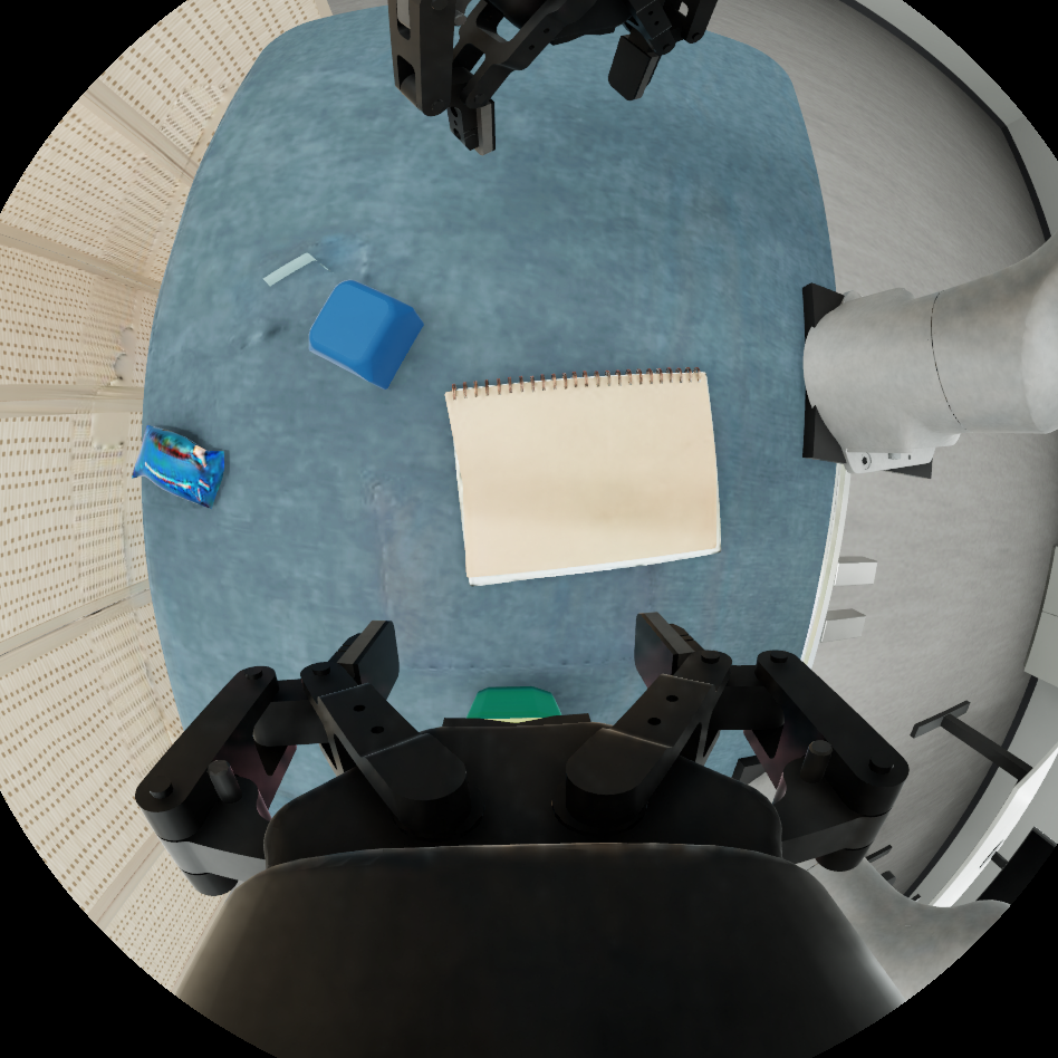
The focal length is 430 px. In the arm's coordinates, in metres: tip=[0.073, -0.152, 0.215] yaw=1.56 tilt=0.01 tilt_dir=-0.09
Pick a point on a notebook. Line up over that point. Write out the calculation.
Notebook: pixel (577, 461)
Spot straight below the gripper: (514, 540)
Offset right in the picture ≈ 0.049 m
Offset up in the picture ≈ 0.060 m
Picture right, in the arm's axes = (cos(yaw), sin(yaw)) = (cos(1.56), sin(1.56)) = (0.011, 1.000)
Picture up, in the arm's axes = (-sin(yaw), cos(yaw)) = (-1.000, 0.011)
Move = offset right × picture right + offset up × picture up = 0.049 × (0.011, 1.000) + 0.060 × (-1.000, 0.011) = (-0.059, 0.050) m
Target = tip + move = (0.073, -0.152) + (-0.059, 0.050) = (0.014, -0.102) m
Distance to move = √((-0.059)² + 0.050²) = 0.077 m
Lined up before the move (within 0.02 m)? 0.077 ≥ 0.02, so no
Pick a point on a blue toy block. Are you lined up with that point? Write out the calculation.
Blue toy block: pixel (354, 337)
Spot straight below the gripper: (514, 540)
Offset right in the picture ≈ -0.106 m
Offset up in the picture ≈ 0.150 m
Picture right, in the arm's axes = (cos(yaw), sin(yaw)) = (cos(1.56), sin(1.56)) = (0.011, 1.000)
Picture up, in the arm's axes = (-sin(yaw), cos(yaw)) = (-1.000, 0.011)
Move = offset right × picture right + offset up × picture up = -0.106 × (0.011, 1.000) + 0.150 × (-1.000, 0.011) = (-0.151, -0.104) m
Target = tip + move = (0.073, -0.152) + (-0.151, -0.104) = (-0.078, -0.256) m
Distance to move = √((-0.151)² + (-0.104)²) = 0.183 m
Lined up (within 0.02 m)? 0.183 ≥ 0.02, so no
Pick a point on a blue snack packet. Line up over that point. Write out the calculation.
Blue snack packet: pixel (188, 463)
Spot straight below the gripper: (514, 540)
Offset right in the picture ≈ -0.291 m
Offset up in the picture ≈ 0.074 m
Picture right, in the arm's axes = (cos(yaw), sin(yaw)) = (cos(1.56), sin(1.56)) = (0.011, 1.000)
Picture up, in the arm's axes = (-sin(yaw), cos(yaw)) = (-1.000, 0.011)
Move = offset right × picture right + offset up × picture up = -0.291 × (0.011, 1.000) + 0.074 × (-1.000, 0.011) = (-0.077, -0.290) m
Target = tip + move = (0.073, -0.152) + (-0.077, -0.290) = (-0.004, -0.442) m
Distance to move = √((-0.077)² + (-0.290)²) = 0.300 m
Lined up before the move (within 0.02 m)? 0.300 ≥ 0.02, so no
